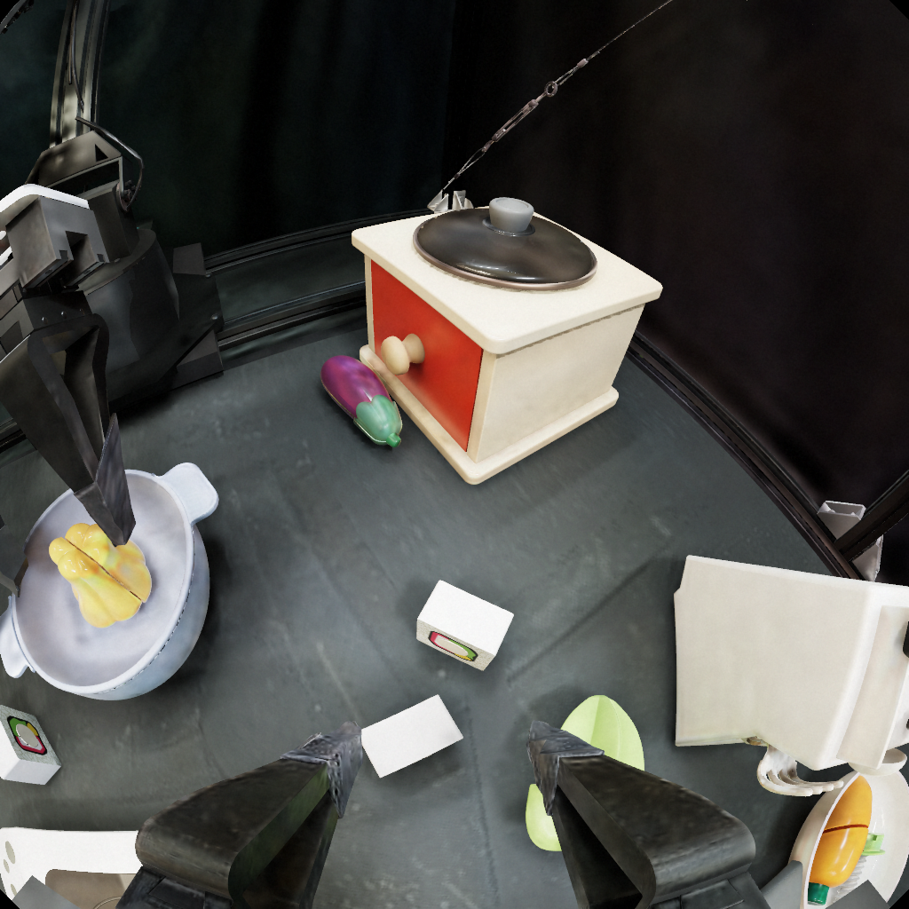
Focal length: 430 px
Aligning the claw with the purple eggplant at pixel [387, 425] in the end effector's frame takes 1.5 in left and 3.3 in up.
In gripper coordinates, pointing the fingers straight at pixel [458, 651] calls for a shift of 0.2 in right and 0.6 in down.
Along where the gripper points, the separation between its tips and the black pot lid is 5.0 in.
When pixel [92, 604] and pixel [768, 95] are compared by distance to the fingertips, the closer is pixel [92, 604].
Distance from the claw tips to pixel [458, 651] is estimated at 2.8 in.
